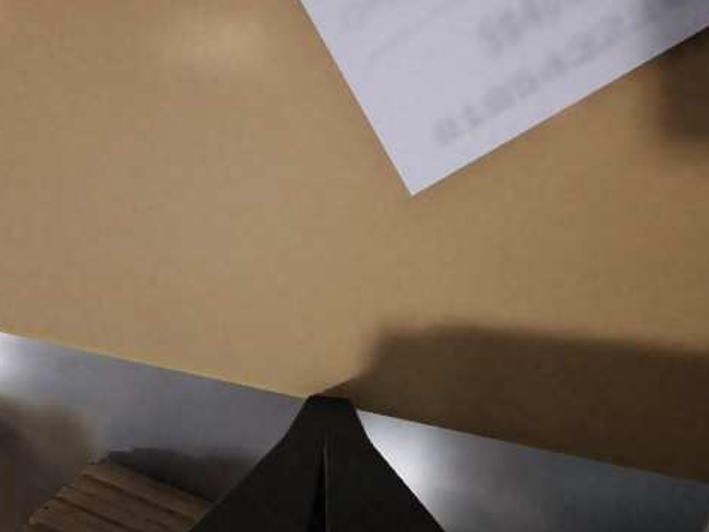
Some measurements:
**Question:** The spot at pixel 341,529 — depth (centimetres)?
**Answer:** 5cm.

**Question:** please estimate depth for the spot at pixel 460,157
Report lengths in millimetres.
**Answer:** 72mm.

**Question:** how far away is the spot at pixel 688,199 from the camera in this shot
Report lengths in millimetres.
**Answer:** 71mm.

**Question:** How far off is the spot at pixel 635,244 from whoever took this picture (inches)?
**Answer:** 3in.

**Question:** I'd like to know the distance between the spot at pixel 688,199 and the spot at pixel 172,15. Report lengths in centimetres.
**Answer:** 9cm.

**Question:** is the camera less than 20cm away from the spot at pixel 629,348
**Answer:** Yes.

